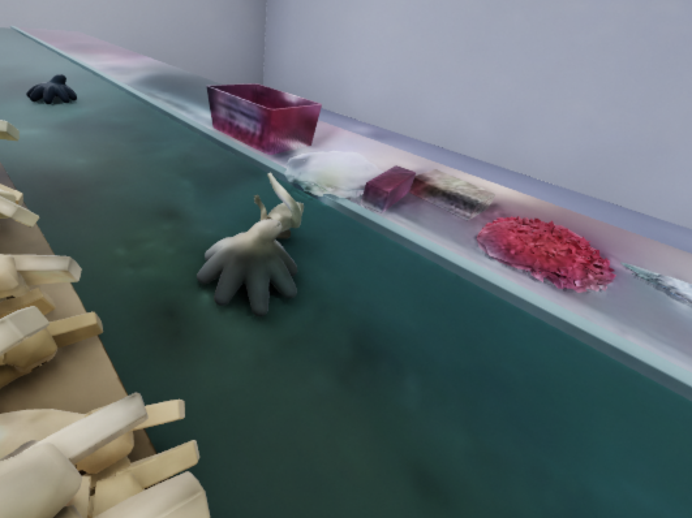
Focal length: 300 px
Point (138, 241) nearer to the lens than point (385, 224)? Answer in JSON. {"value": true}
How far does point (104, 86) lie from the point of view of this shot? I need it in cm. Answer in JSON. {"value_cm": 91.1}
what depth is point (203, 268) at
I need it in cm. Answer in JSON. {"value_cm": 32.0}
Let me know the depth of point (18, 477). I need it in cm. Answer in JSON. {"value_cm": 7.6}
